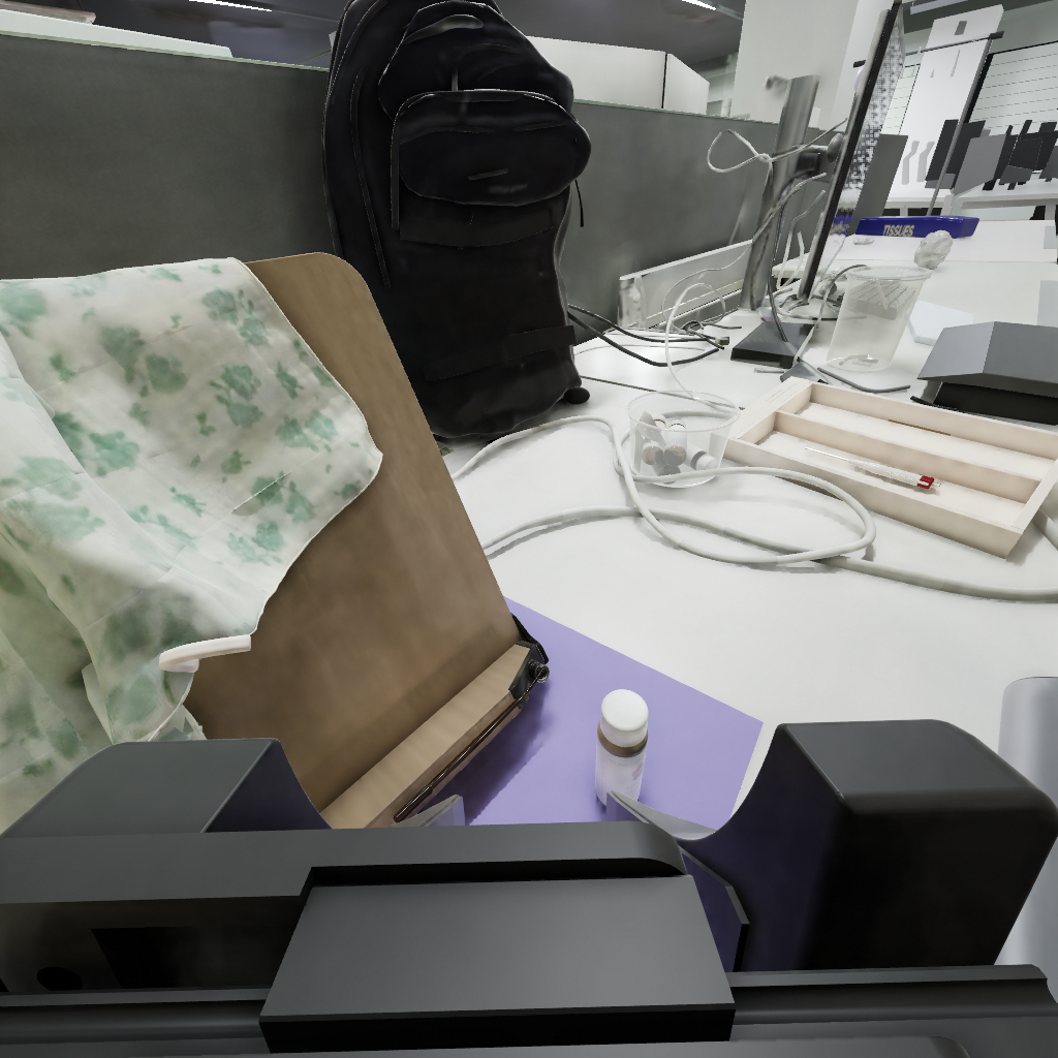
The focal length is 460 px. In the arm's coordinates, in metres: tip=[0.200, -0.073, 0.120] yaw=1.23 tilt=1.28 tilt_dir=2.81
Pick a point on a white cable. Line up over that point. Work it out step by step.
White cable: at (625, 469)
Going straight down, the gripper lands at: (549, 915)
Error right in the picture ≈ 0.101 m
Error up in the picture ≈ 0.359 m
Picture right, in the arm's axes = (cos(yaw), sin(yaw)) = (cos(1.23), sin(1.23)) = (0.334, 0.942)
Picture up, in the arm's axes = (-sin(yaw), cos(yaw)) = (-0.942, 0.334)
Move = error right × picture right + error up × picture up = 0.101 × (0.334, 0.942) + 0.359 × (-0.942, 0.334) = (-0.304, 0.215) m
Goal = tip + move = (0.200, -0.073) + (-0.304, 0.215) = (-0.104, 0.142) m
Distance to move = √((-0.304)² + 0.215²) = 0.372 m
Lined up to begin with (within 0.02 m)? 0.372 ≥ 0.02, so no
